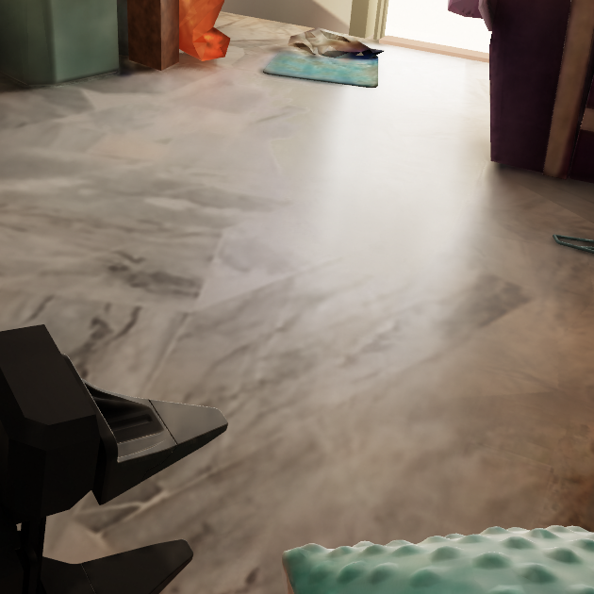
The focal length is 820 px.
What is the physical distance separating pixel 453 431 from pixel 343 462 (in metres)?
0.175

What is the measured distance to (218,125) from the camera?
217.2 centimetres

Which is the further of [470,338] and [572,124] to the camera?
[572,124]

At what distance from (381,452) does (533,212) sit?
36.98 inches

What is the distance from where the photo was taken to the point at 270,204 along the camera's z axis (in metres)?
1.754

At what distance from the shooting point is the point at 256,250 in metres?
1.561

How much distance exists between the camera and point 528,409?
3.883 feet

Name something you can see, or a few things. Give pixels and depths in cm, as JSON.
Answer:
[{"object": "hanger", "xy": [583, 248], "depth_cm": 166.3}]

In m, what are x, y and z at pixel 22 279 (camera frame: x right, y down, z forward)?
(-0.467, -0.030, 1.401)

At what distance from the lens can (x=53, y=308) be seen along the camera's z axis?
132.7 cm

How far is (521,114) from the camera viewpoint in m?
1.995

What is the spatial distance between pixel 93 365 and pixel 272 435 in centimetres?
29.8

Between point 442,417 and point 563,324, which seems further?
point 563,324

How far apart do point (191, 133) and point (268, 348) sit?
995 mm

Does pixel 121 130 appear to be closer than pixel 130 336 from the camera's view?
No

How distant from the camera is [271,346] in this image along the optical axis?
50.32 inches

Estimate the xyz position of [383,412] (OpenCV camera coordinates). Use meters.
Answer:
(0.122, 0.163, 1.153)

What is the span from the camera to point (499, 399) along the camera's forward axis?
120.0 centimetres
